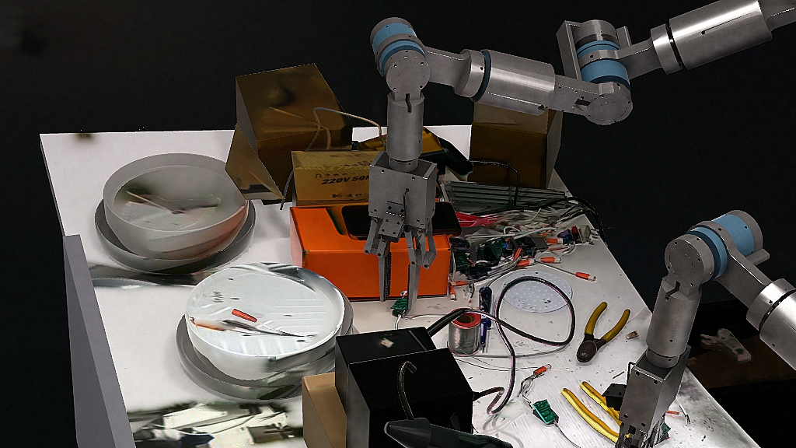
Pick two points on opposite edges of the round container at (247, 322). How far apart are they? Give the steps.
True size ~ 21.5 cm
Edge pixels: (190, 340), (340, 293)
Size in the image = sqrt((340 - 190)**2 + (340 - 293)**2) = 157 px
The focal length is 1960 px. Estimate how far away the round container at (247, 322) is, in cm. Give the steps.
Depth = focal length * true size / size in the image = 1960 * 21.5 / 157 = 268.4 cm
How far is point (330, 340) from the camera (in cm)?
253.8
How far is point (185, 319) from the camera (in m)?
2.66
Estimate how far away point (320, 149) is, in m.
2.92
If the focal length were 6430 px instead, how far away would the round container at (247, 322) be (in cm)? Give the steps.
Depth = focal length * true size / size in the image = 6430 * 21.5 / 157 = 880.5 cm
